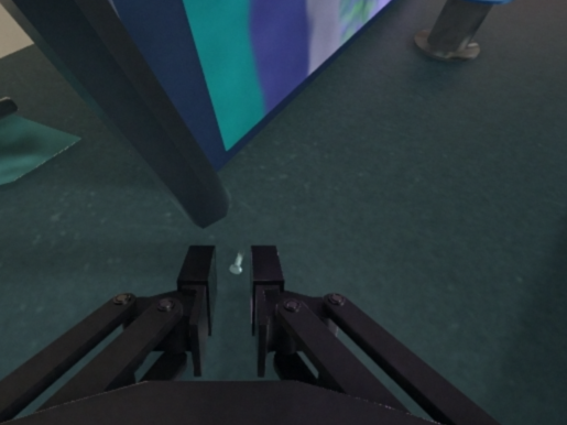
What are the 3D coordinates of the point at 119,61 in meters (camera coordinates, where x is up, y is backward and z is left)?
(0.028, -0.051, 0.032)

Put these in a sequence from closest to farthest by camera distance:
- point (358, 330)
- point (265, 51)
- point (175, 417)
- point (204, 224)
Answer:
point (175, 417) → point (358, 330) → point (204, 224) → point (265, 51)

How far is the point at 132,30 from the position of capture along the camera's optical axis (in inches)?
3.31

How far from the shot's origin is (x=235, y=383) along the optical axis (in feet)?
0.13

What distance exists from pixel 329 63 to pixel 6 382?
22.4 centimetres

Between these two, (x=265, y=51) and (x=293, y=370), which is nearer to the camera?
(x=293, y=370)

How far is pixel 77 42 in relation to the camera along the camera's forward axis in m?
0.05

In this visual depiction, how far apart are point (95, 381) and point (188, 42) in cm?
11.0

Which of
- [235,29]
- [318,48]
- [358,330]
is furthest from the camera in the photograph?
[318,48]

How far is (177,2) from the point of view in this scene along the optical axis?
0.311 ft

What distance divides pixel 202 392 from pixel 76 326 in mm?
31

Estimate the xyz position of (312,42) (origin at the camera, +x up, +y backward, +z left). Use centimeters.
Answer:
(9.8, -17.6, -1.3)

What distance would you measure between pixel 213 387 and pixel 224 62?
0.397 feet

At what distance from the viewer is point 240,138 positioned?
14.6 cm

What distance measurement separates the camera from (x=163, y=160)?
0.07 m

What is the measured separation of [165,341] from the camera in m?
0.06

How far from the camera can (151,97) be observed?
0.06m

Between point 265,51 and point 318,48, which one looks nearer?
point 265,51

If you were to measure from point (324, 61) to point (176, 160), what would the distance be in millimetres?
162

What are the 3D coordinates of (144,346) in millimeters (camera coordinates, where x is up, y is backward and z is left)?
(-24, -46, 26)

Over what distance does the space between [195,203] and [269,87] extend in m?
0.10

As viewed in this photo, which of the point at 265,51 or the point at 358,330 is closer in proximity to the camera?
the point at 358,330

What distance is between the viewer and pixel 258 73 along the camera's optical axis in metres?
0.14
